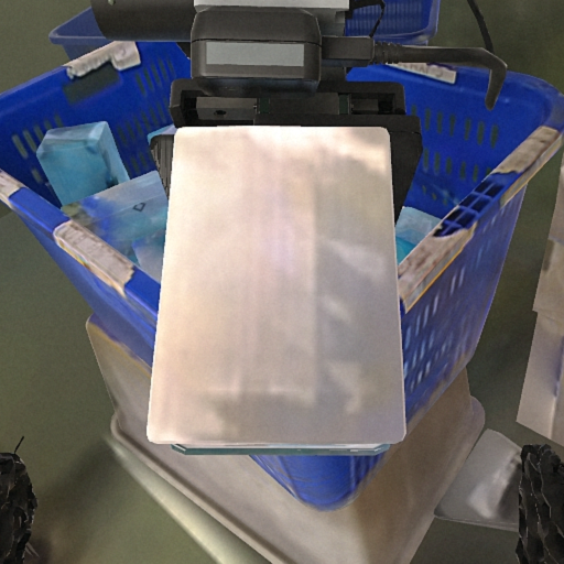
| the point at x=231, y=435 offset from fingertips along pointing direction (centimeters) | 3 |
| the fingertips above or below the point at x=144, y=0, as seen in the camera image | below |
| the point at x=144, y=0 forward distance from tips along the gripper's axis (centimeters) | 23 |
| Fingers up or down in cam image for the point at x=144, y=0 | up |
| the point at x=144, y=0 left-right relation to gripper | left |
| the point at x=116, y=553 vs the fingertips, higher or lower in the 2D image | lower |
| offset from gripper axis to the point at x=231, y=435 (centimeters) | 1 left / 2 down |
